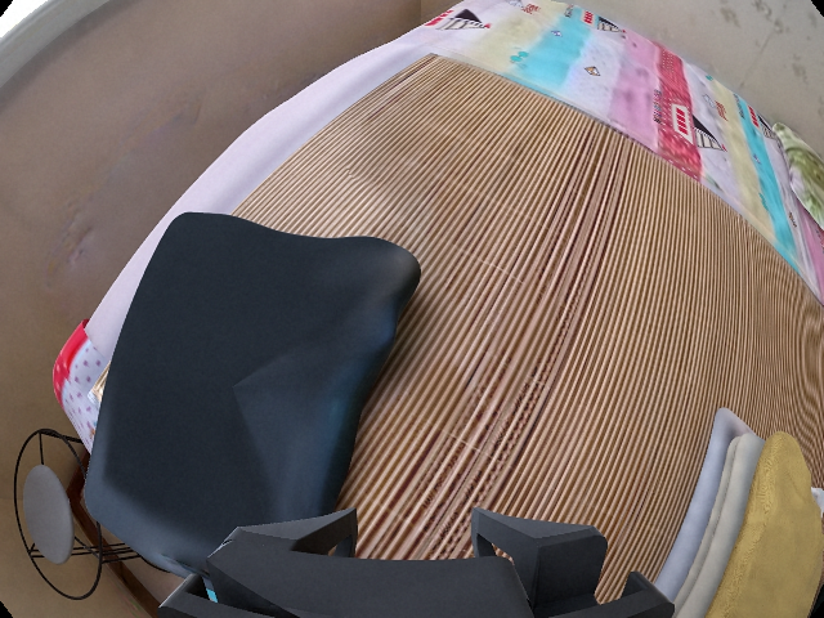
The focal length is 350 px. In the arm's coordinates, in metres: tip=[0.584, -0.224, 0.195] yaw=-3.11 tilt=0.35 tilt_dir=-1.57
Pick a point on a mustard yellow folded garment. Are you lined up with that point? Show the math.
Mustard yellow folded garment: at (777, 447)
Spot straight below the gripper: (411, 492)
Gap right in the image ≈ 0.335 m
Gap up in the image ≈ -0.016 m (as if seen from straight overhead; perspective puts the point's pixel above the landing spot)
Image right, in the arm's axes = (cos(yaw), sin(yaw)) = (cos(-3.11), sin(-3.11)) = (-1.000, -0.032)
Image up, in the arm's axes = (-sin(yaw), cos(yaw)) = (0.032, -1.000)
Move = gap right * image right + gap up * image up = 0.335 * (-1.000, -0.032) + (-0.016) * (0.032, -1.000) = (-0.336, 0.005) m
Target = tip + move = (0.584, -0.224) + (-0.336, 0.005) = (0.248, -0.219) m
Length of the move = sqrt((-0.336)^2 + 0.005^2) = 0.336 m
Lined up (within 0.02 m)? 0.336 >= 0.02, so no
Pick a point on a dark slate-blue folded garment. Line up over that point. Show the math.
Dark slate-blue folded garment: at (215, 359)
Spot straight below the gripper: (411, 492)
Gap right in the image ≈ -0.149 m
Gap up in the image ≈ 0.092 m
Image right, in the arm's axes = (cos(yaw), sin(yaw)) = (cos(-3.11), sin(-3.11)) = (-1.000, -0.032)
Image up, in the arm's axes = (-sin(yaw), cos(yaw)) = (0.032, -1.000)
Move = gap right * image right + gap up * image up = -0.149 * (-1.000, -0.032) + 0.092 * (0.032, -1.000) = (0.152, -0.087) m
Target = tip + move = (0.584, -0.224) + (0.152, -0.087) = (0.736, -0.311) m
Length of the move = sqrt(0.152^2 + (-0.087)^2) = 0.175 m
Lined up already (within 0.02 m)? 0.175 >= 0.02, so no
